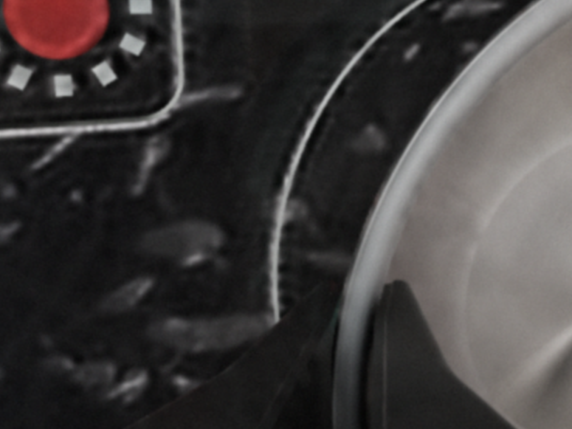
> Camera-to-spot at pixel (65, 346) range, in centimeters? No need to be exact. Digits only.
14
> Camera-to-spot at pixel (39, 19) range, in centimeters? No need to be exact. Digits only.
12
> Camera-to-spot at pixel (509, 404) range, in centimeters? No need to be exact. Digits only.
14
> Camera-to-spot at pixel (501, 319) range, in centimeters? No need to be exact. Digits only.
14
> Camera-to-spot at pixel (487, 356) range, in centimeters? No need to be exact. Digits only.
14
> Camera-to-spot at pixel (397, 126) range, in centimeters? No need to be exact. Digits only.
14
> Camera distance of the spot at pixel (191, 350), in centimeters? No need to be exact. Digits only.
14
